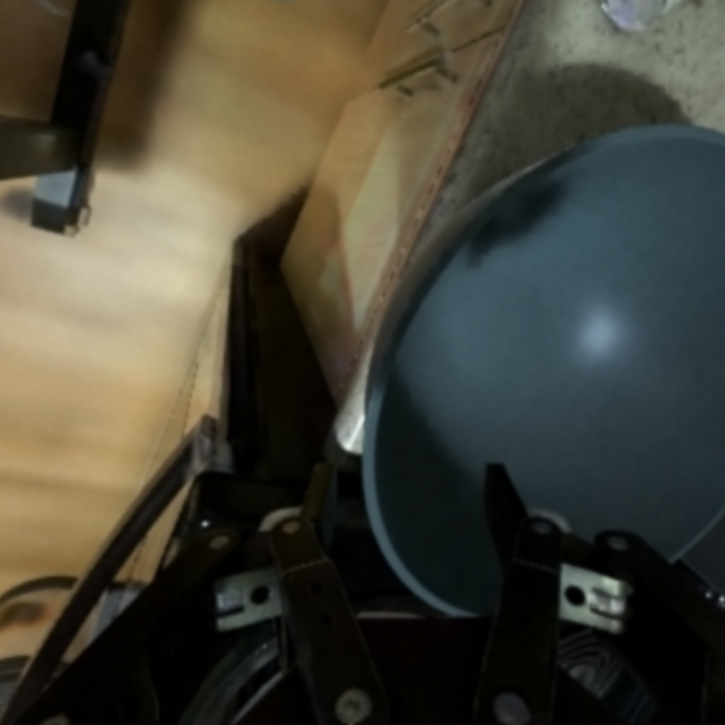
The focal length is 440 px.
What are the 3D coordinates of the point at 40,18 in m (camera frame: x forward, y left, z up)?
(0.789, 0.625, 0.688)

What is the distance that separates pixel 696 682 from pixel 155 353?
1.209m

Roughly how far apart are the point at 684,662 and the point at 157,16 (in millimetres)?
1185

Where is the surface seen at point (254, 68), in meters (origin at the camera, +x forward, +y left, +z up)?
(0.903, 0.242, 0.689)

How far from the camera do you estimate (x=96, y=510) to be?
131.3 centimetres

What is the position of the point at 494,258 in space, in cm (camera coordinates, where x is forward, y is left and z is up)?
(31.0, -10.1, 8.5)

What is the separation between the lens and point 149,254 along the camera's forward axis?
40.96 inches

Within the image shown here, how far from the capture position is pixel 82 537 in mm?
1340

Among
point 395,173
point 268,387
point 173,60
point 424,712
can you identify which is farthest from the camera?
point 173,60

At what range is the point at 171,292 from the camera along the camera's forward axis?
1.093 metres

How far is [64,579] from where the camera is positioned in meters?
1.369

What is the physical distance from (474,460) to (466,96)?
0.332 metres

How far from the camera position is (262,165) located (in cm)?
100.4

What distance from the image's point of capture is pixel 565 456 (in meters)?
0.364

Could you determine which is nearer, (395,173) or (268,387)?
(268,387)

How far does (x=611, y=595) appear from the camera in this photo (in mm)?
120

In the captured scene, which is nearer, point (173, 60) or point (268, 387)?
point (268, 387)

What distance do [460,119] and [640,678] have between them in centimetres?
40.4

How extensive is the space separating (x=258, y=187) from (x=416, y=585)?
3.274ft

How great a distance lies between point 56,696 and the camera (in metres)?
0.092

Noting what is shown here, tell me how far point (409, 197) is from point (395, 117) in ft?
0.656

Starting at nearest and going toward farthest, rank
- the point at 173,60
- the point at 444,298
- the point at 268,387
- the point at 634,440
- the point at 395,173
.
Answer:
the point at 444,298
the point at 634,440
the point at 268,387
the point at 395,173
the point at 173,60
